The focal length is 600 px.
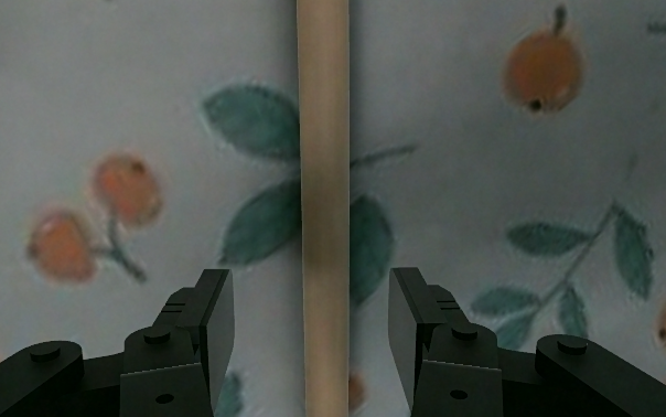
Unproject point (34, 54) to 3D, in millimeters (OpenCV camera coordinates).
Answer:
(-93, -48, 185)

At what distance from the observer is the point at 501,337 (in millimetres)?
214

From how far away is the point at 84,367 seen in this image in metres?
0.11

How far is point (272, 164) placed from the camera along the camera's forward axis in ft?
0.64

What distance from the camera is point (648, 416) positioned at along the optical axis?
90mm

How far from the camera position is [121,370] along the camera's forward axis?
11.1 centimetres

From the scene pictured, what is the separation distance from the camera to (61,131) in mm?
191

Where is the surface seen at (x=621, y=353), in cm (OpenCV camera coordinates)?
(10.3, 5.2, 21.7)

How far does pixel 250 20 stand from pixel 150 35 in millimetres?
31

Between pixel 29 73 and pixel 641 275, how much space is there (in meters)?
0.21

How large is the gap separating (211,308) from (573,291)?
0.14 metres

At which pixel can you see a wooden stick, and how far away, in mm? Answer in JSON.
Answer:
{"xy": [321, 331], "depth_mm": 195}

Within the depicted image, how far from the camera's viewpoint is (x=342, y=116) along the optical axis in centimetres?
18.0

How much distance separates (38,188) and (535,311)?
6.85 inches

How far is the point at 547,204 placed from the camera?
0.20 metres
